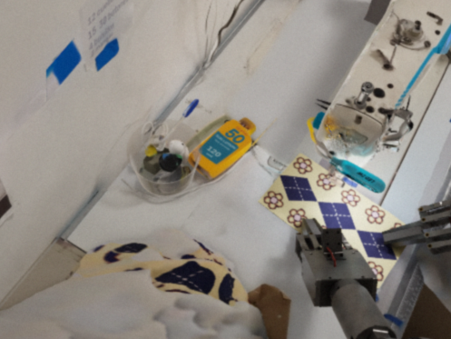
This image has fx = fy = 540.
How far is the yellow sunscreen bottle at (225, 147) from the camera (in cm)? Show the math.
True span: about 6.5 cm
Edges: (213, 132), (236, 160)
Apparent span = sqrt((236 - 213)^2 + (160 - 132)^2) = 36 px
Distance from the camera = focal length * true span / apparent span = 540 * 6.5 / 36 = 97.5 cm
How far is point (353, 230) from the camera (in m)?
0.91
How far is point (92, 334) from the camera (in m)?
0.76
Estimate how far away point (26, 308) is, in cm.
80.2
